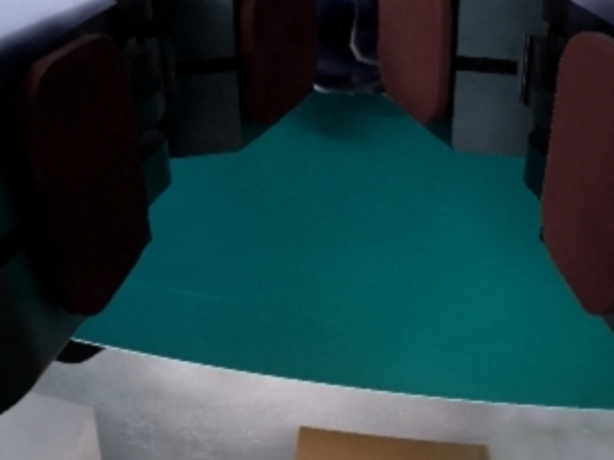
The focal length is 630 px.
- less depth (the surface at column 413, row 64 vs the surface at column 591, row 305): The surface at column 591, row 305.
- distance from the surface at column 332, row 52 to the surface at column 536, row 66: 169 millimeters.
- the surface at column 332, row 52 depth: 253 millimeters.
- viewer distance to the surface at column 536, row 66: 93 millimeters.
